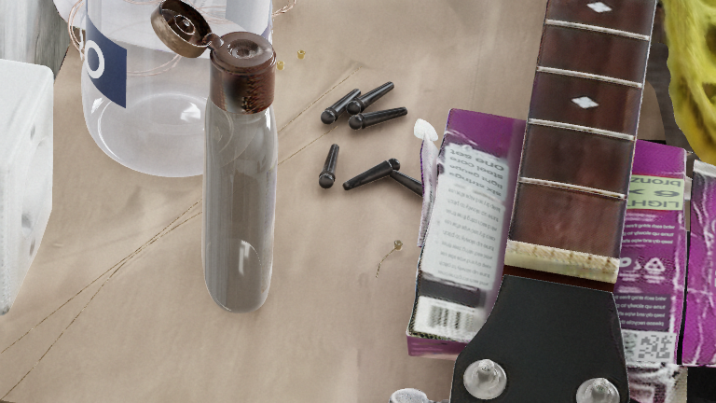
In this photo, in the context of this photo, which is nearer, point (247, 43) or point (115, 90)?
point (247, 43)

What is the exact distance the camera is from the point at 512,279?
83.9 centimetres

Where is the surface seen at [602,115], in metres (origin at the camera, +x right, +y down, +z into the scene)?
(0.100, -0.035, 0.898)

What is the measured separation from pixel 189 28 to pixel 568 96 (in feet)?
0.52

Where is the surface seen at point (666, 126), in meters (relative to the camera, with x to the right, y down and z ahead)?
(0.140, -0.034, 0.997)

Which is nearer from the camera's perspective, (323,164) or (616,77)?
(616,77)

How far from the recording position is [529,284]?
0.84 metres

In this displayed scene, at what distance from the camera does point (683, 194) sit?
35.40 inches

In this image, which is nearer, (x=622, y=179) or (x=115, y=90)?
(x=622, y=179)

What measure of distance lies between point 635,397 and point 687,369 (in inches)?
2.06

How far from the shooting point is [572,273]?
84.1 cm

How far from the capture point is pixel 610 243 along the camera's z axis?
84.8 cm

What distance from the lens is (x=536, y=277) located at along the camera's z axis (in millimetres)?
842

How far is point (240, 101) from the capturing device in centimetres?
86.9

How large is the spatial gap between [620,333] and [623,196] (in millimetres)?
64

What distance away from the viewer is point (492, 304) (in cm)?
85.8

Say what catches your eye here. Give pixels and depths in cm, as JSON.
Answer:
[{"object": "small bottle", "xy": [238, 190], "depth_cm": 88.0}, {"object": "black bridge pin", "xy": [418, 189], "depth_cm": 99.5}]

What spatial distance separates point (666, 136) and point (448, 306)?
0.640 ft
